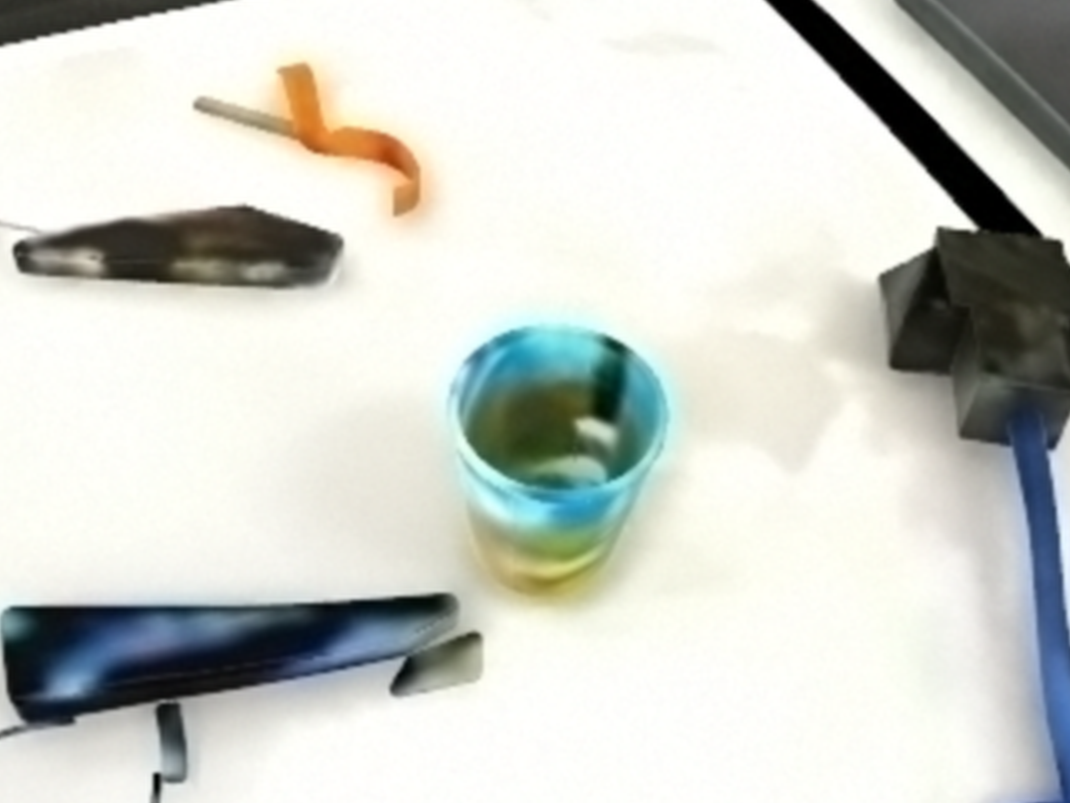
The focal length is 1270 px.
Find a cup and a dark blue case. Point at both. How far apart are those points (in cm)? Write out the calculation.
Cup: at (575, 451), depth: about 46.3 cm
Dark blue case: at (111, 651), depth: about 41.1 cm
Gap across the image: about 17.4 cm
Depth gap = 46.3 - 41.1 = 5.2 cm
Distance = sqrt(gap across the image^2 + depth gap^2) = sqrt(17.4^2 + 5.2^2) = 18.2 cm
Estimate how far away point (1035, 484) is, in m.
0.428
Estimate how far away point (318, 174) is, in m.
0.617
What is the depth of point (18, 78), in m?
0.691
